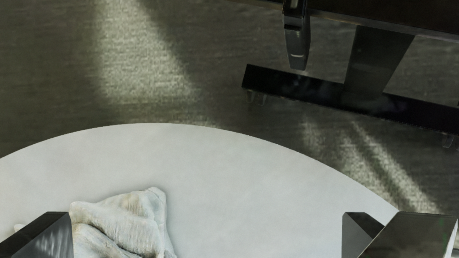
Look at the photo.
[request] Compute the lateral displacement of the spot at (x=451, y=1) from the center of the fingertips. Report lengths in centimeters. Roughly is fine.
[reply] 21 cm right
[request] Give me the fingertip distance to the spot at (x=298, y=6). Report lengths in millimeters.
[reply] 337 mm
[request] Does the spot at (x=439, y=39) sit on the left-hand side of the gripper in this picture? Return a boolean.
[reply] false
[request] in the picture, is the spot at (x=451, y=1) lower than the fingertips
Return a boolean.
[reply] false
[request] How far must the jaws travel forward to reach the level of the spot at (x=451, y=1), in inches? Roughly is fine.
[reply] 13 in
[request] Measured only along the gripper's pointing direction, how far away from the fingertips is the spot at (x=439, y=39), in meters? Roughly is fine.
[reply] 0.35 m
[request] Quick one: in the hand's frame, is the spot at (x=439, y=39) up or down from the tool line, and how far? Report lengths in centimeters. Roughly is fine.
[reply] 10 cm up
